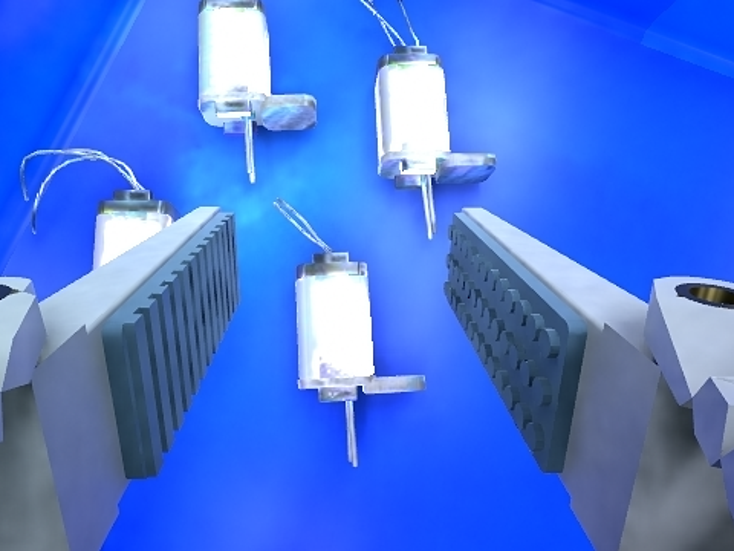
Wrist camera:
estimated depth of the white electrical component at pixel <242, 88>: 0.177 m
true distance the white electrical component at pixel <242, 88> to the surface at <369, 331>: 0.096 m
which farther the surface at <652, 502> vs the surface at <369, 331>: the surface at <369, 331>
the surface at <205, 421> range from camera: 0.174 m
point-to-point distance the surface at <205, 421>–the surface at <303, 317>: 0.052 m
